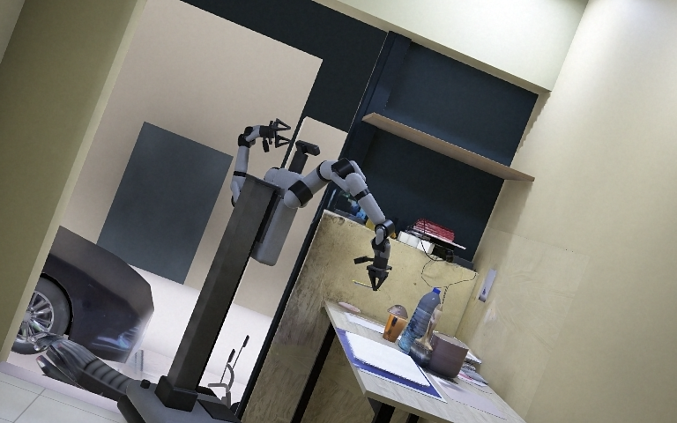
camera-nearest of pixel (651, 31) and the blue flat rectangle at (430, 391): the blue flat rectangle at (430, 391)
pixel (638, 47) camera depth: 10.4 ft
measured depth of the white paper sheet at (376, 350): 9.8 ft
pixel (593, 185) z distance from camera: 10.1 ft
